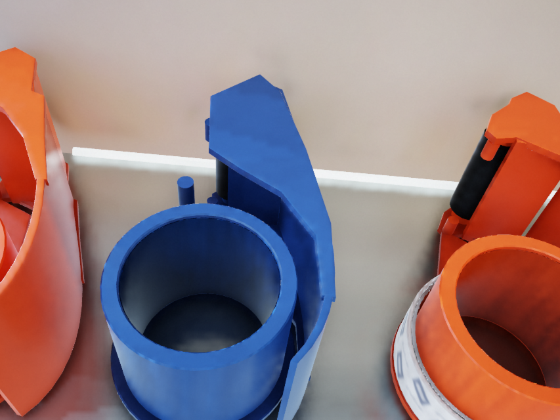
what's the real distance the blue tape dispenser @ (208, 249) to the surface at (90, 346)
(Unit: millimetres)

That's roughly 72 mm.

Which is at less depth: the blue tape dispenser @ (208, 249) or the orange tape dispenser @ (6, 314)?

Going with the orange tape dispenser.

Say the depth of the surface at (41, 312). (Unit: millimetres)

Roughly 206 mm.

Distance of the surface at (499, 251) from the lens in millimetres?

Close to 230 mm.

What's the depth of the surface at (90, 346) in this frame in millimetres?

Approximately 248 mm.

